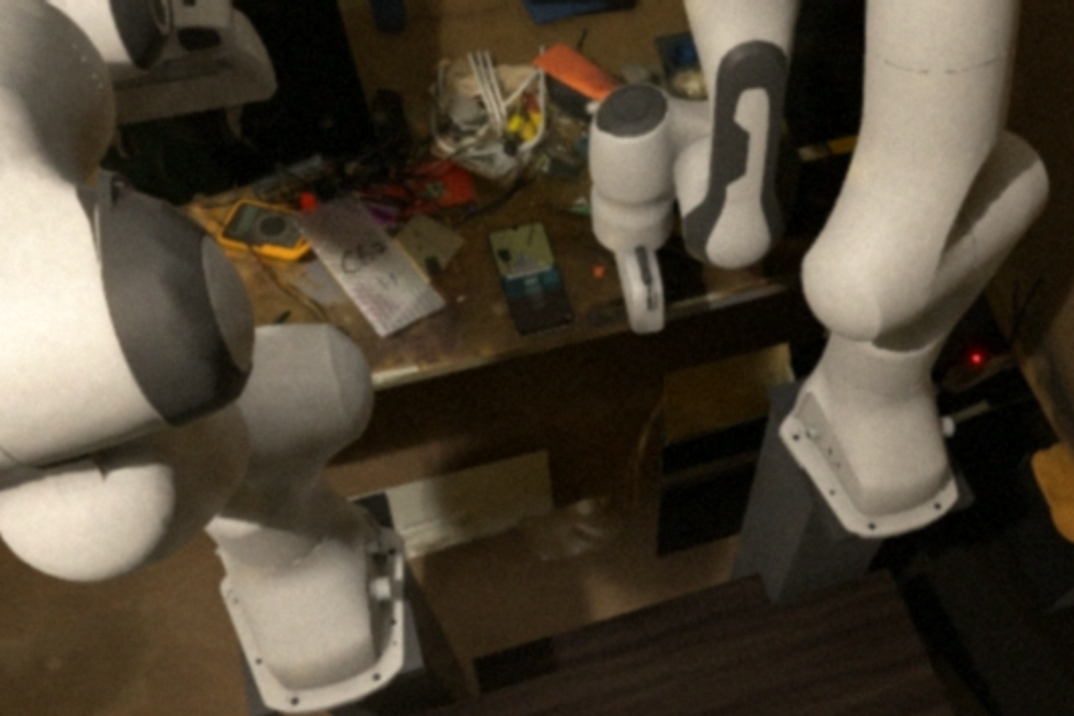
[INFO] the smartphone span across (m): 0.07
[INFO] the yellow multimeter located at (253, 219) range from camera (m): 1.28
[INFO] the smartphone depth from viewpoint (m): 1.29
